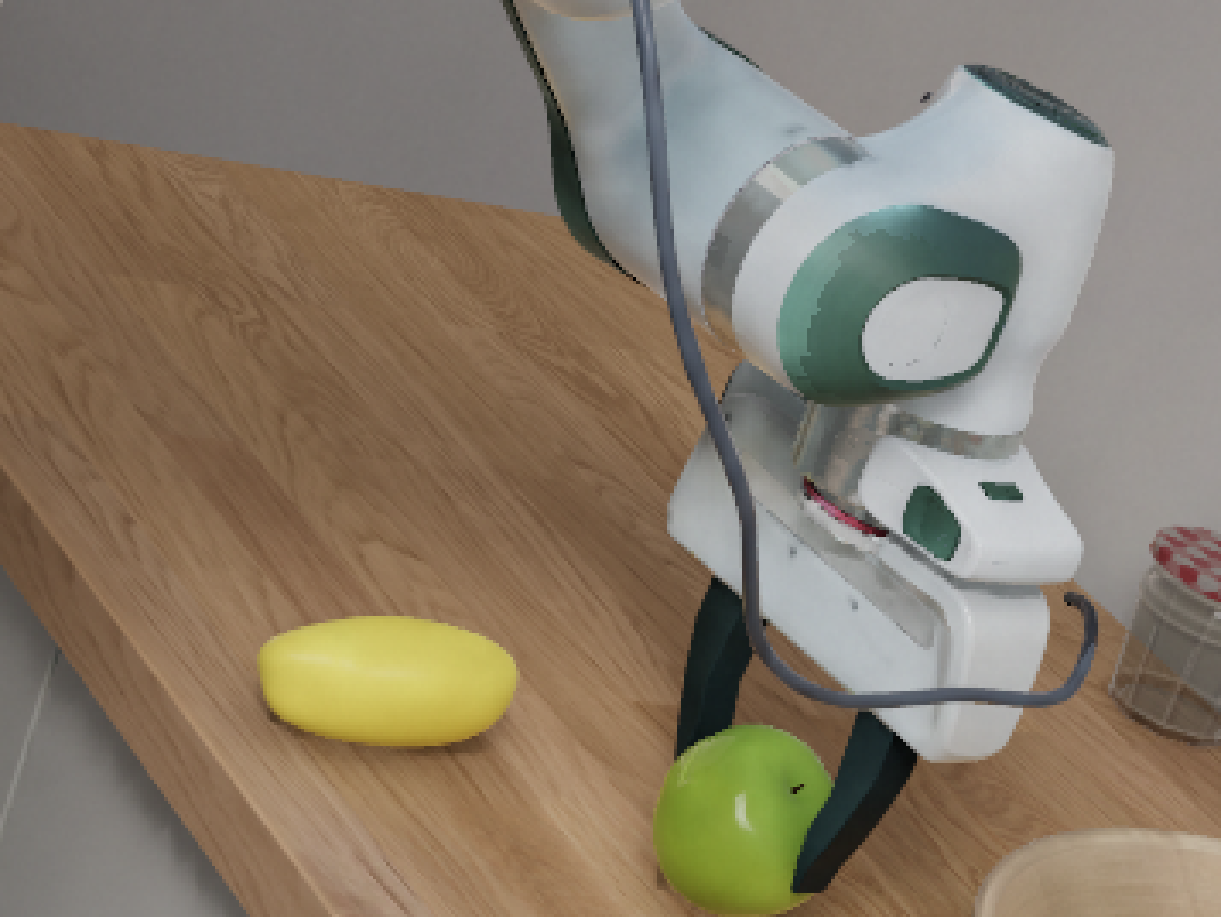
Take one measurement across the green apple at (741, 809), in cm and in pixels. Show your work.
Physical span ≈ 8.3 cm
Opposite edges: (721, 916), (757, 725)
Span in pixels = √((757 − 721)² + (916 − 725)²) = 194 px
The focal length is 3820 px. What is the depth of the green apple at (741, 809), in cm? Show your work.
Depth = focal length × physical span / span in pixels = 3820 × 8.3 / 194 = 163.4 cm
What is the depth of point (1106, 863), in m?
1.573
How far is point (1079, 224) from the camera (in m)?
1.506
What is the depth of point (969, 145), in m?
1.471
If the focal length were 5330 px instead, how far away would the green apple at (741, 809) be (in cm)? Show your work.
Depth = focal length × physical span / span in pixels = 5330 × 8.3 / 194 = 228.0 cm
